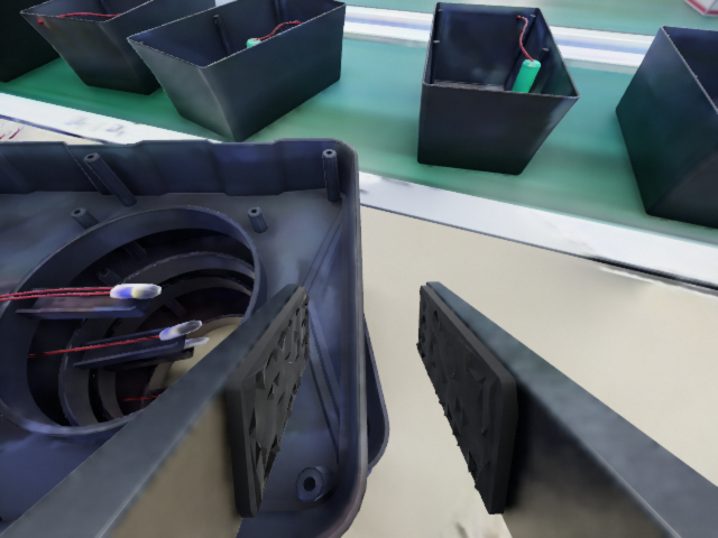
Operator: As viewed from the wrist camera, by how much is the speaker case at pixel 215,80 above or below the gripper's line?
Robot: Up: 17.9 centimeters
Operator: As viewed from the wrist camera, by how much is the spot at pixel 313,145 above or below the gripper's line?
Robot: Up: 6.7 centimeters
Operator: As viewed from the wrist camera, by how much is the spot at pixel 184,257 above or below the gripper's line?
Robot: Up: 0.5 centimeters
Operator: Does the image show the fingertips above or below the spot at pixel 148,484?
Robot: Above
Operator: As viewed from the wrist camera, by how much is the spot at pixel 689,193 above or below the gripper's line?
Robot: Up: 5.0 centimeters
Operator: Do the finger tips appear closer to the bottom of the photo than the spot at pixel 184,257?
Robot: Yes
